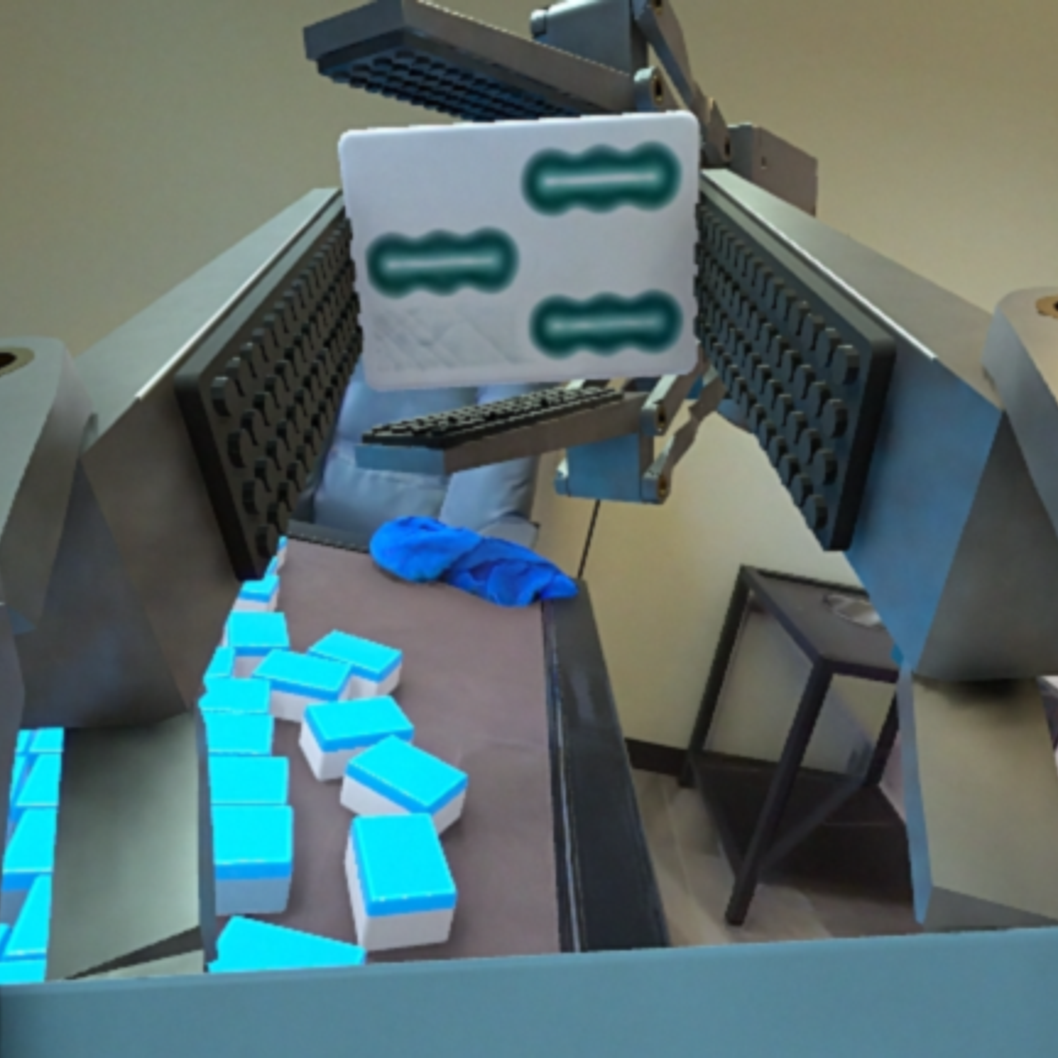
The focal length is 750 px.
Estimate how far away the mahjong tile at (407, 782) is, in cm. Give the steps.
True span ≈ 6.1 cm
Edge pixels: (345, 767), (464, 797)
Apparent span = √((464 - 345)² + (797 - 767)²) = 123 px
Distance from the camera = focal length × true span / apparent span = 750 × 6.1 / 123 = 37.2 cm
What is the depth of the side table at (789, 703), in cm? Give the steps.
True span ≈ 67.0 cm
Edge pixels: (780, 571), (803, 908)
Apparent span = √((803 - 780)² + (908 - 571)²) = 338 px
Distance from the camera = focal length × true span / apparent span = 750 × 67.0 / 338 = 148.7 cm
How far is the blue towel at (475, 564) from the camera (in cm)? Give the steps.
True span ≈ 19.5 cm
Edge pixels: (374, 536), (575, 593)
Apparent span = √((575 - 374)² + (593 - 536)²) = 209 px
Distance from the camera = focal length × true span / apparent span = 750 × 19.5 / 209 = 70.0 cm
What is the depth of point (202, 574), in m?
0.061
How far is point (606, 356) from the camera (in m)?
0.115
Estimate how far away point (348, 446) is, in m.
1.331
